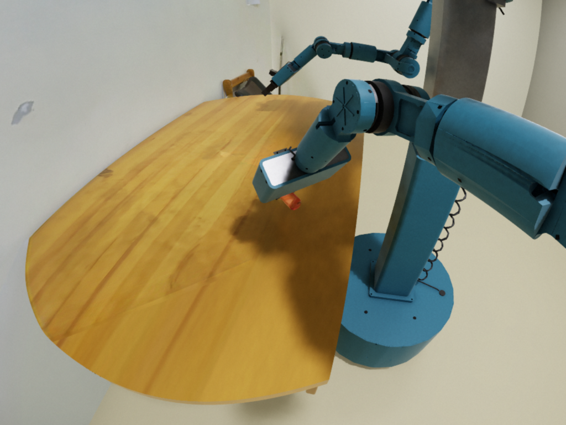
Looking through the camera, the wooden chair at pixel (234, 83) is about 150.9 centimeters away.
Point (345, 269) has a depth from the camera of 43.9 centimeters.
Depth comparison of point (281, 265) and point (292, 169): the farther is point (281, 265).
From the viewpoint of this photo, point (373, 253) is 108.4 centimeters away.
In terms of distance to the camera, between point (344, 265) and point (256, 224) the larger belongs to point (256, 224).
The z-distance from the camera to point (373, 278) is 97.0 centimeters.
